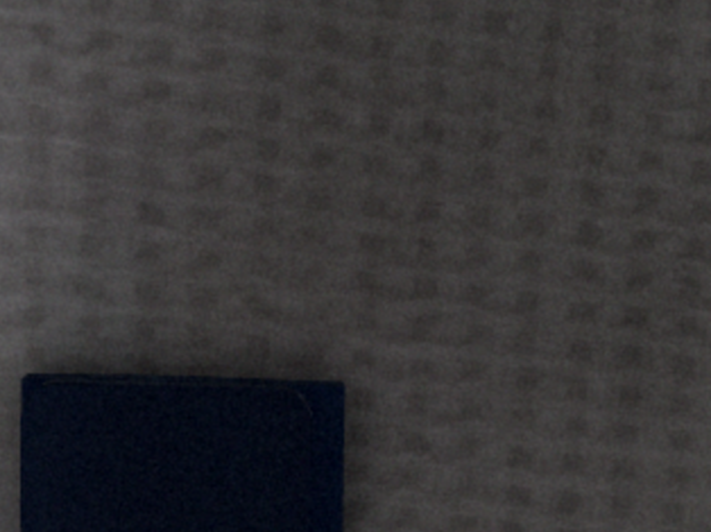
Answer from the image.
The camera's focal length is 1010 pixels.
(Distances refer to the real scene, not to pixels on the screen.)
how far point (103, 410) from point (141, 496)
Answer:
Roughly 0.8 inches
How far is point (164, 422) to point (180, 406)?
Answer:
Roughly 0.2 inches
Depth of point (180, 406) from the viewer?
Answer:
Roughly 7.8 inches
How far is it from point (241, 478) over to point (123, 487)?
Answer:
Roughly 0.9 inches
